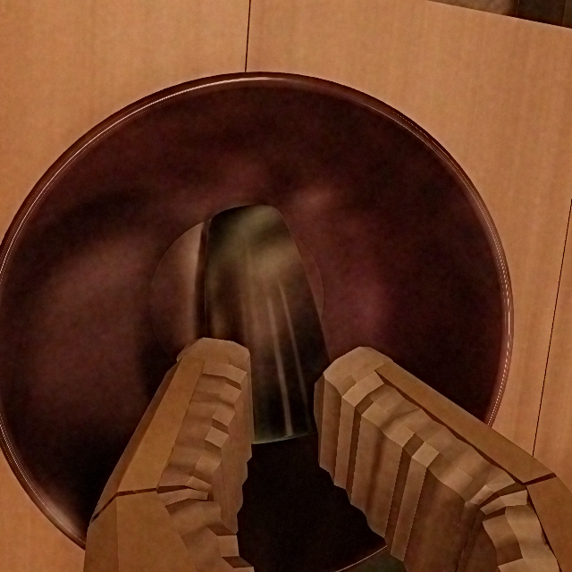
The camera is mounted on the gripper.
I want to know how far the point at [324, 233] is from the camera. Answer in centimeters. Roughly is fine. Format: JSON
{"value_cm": 21}
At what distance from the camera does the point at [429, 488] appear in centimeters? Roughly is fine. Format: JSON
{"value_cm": 10}
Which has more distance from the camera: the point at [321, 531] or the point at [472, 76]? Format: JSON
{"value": "point at [472, 76]"}
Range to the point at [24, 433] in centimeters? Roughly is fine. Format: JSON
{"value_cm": 14}
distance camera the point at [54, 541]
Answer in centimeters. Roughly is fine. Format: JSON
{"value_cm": 22}
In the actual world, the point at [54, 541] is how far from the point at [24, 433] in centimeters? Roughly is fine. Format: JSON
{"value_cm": 10}
